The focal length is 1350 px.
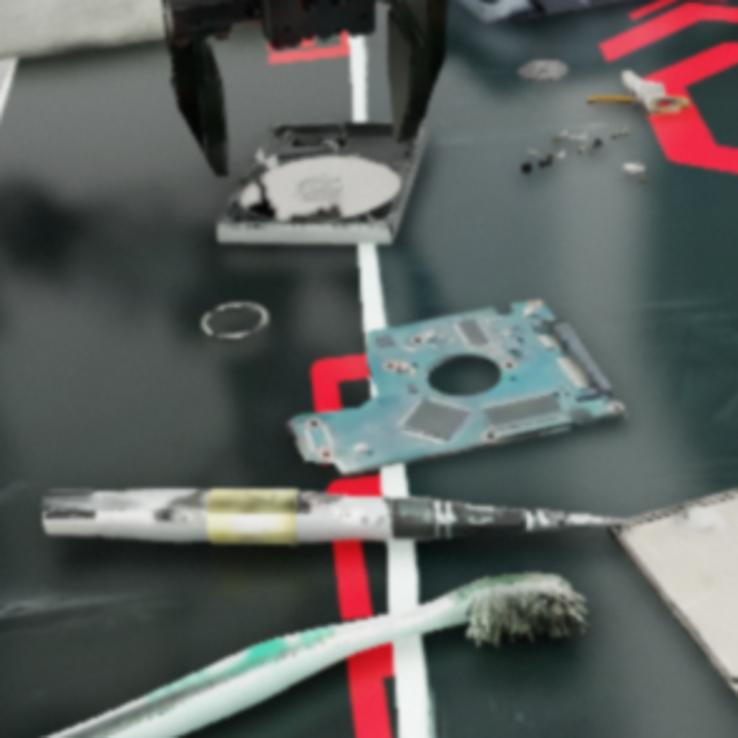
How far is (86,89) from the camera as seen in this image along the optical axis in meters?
0.69

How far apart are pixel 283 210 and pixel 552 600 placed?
0.26 metres

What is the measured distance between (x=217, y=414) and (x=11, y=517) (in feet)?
0.24

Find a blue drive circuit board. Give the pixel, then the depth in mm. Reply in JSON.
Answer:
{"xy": [404, 361], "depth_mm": 446}

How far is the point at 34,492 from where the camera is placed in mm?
406

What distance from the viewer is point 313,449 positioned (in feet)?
1.34

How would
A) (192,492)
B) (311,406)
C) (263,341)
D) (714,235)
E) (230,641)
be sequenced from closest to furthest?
(230,641)
(192,492)
(311,406)
(263,341)
(714,235)

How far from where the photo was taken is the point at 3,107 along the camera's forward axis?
0.68 m

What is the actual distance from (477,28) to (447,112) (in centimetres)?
10.7

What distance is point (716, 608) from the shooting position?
34.0 centimetres

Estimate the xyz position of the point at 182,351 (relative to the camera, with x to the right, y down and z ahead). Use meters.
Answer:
(-0.065, -0.006, 0.468)

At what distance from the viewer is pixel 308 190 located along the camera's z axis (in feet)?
1.80

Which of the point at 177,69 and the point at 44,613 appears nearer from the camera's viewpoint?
the point at 44,613

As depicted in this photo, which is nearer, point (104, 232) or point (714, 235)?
point (714, 235)

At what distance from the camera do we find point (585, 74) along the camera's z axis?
2.125 ft

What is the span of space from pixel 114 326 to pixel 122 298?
2.0 cm

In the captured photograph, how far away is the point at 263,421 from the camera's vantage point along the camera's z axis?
0.43m

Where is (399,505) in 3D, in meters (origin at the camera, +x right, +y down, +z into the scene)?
(0.008, 0.037, 0.366)
